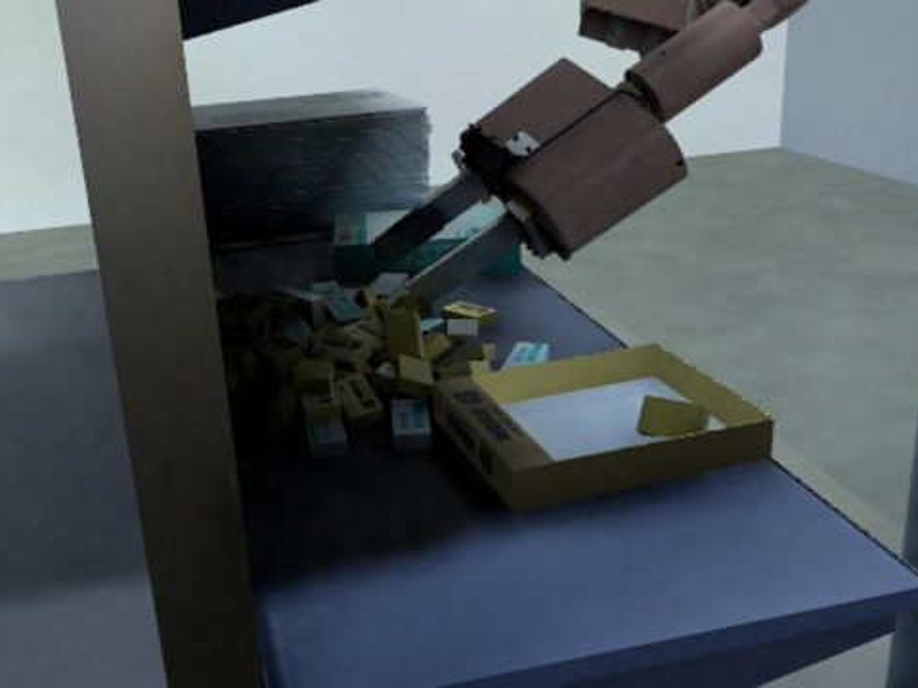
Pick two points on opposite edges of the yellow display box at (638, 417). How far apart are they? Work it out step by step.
Physical span ≈ 16.5 cm
Edges: (461, 448), (744, 399)
Span in the image = √((744 − 461)² + (448 − 399)²) = 287 px
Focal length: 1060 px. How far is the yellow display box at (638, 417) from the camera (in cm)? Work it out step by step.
Depth = focal length × physical span / span in the image = 1060 × 16.5 / 287 = 60.9 cm
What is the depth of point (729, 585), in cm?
47.9
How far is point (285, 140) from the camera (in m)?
1.047
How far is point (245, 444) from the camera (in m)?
0.645
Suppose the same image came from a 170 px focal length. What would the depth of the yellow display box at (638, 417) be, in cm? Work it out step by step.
Depth = focal length × physical span / span in the image = 170 × 16.5 / 287 = 9.8 cm
